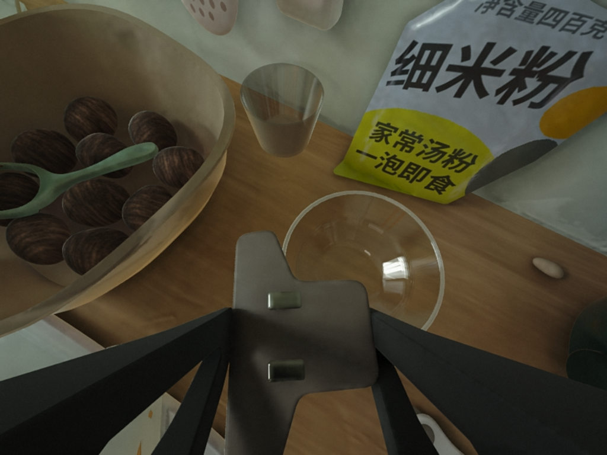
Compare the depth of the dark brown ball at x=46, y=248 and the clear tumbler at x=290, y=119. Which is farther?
The farther one is the clear tumbler.

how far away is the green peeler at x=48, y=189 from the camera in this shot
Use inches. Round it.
The depth is 8 in.

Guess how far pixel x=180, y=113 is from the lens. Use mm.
Depth: 264 mm.

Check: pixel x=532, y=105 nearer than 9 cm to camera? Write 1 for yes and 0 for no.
0

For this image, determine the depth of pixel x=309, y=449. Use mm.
It's roughly 192 mm from the lens.

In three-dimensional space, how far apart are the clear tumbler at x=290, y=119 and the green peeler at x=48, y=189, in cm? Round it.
About 24 cm, straight-line.

